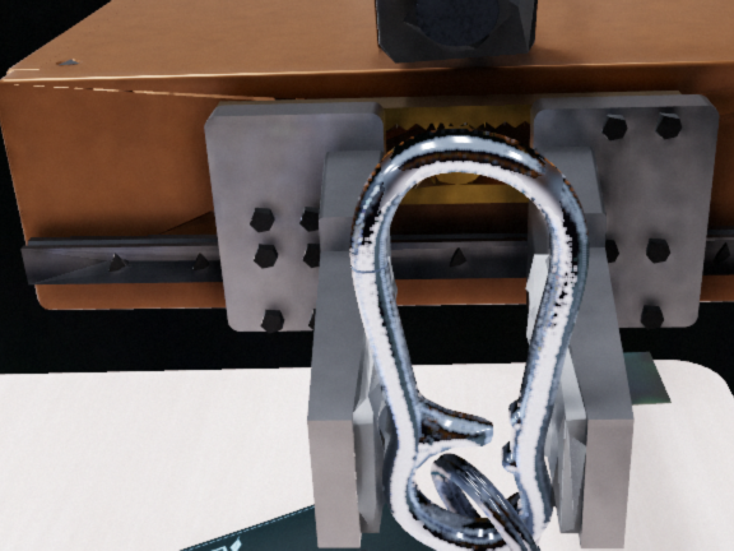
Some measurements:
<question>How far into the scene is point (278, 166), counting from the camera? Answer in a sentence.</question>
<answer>Along the camera's viewing axis, point (278, 166) is 158 mm out.</answer>
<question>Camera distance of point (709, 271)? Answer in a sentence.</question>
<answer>Point (709, 271) lies at roughly 171 mm from the camera.</answer>
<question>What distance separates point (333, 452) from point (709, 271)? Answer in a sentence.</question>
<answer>As the crow flies, point (333, 452) to point (709, 271) is 96 mm.</answer>
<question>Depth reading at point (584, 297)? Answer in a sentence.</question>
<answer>The camera depth at point (584, 297) is 119 mm.</answer>
